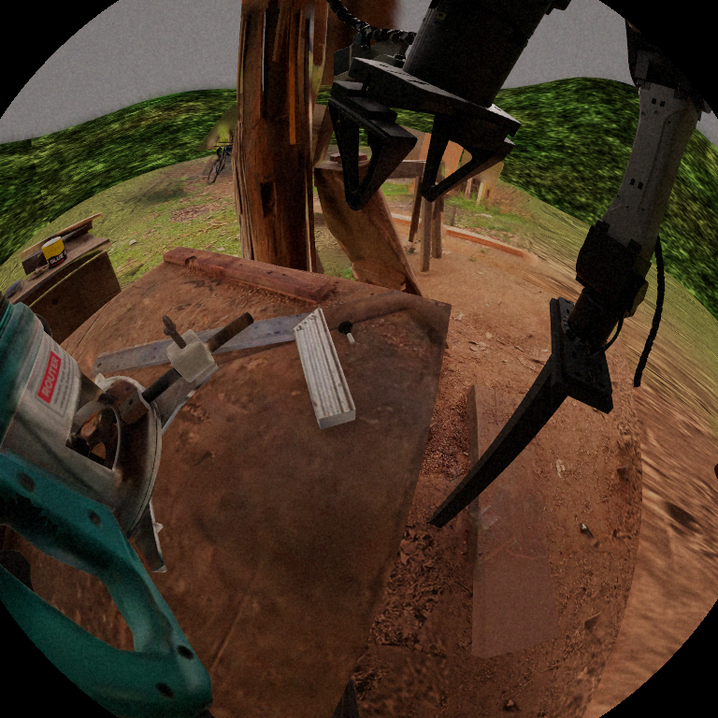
Estimate how far from the lens the reddish-brown wooden plank at (295,286) is.

14.2 in

Not the pixel distance, the real one: how far is the reddish-brown wooden plank at (295,286) from the yellow can at (54,250)?

41.4 in

Find how much deeper the yellow can at (54,250) is than the surface at (527,401) in this image.

6.9 in

Which is the more faraway one, the surface at (244,236) or the steel try square at (311,337)?

the surface at (244,236)

Figure out whether the surface at (341,85) or the surface at (651,197) is nearer the camera.

the surface at (341,85)

If I drew a straight line from the surface at (341,85) to the steel try square at (311,337), how long would it be?

8.7 in

